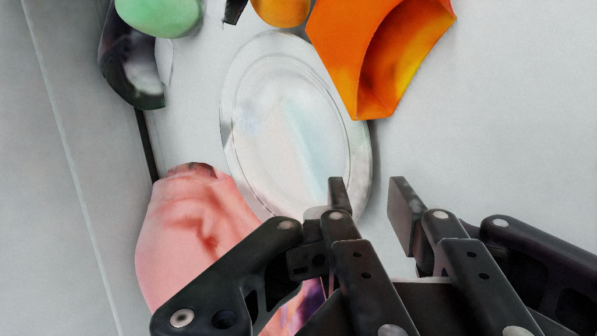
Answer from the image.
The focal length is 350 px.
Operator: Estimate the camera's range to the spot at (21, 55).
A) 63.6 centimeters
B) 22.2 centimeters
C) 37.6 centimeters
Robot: C
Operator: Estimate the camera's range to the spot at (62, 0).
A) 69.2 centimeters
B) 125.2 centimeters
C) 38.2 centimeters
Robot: C
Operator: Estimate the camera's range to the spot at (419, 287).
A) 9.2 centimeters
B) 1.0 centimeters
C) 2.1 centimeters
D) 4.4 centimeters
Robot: A
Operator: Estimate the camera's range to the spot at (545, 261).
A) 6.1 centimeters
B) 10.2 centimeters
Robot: B
